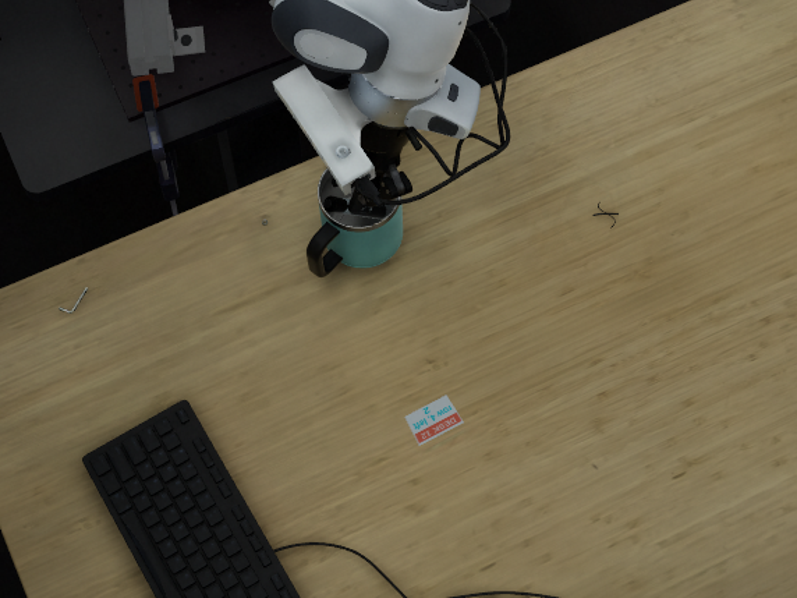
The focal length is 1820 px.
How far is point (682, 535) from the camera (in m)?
1.927
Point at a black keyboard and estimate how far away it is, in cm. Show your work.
Location: (191, 524)
Edges: (135, 559), (242, 497)
Size in pixels = √((242 − 135)² + (559 − 497)²) = 124 px
True size ≈ 12.4 cm
Distance = focal length × true size ÷ size in pixels = 1820 × 12.4 ÷ 124 = 182.0 cm
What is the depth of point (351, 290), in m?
2.032
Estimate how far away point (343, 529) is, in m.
1.914
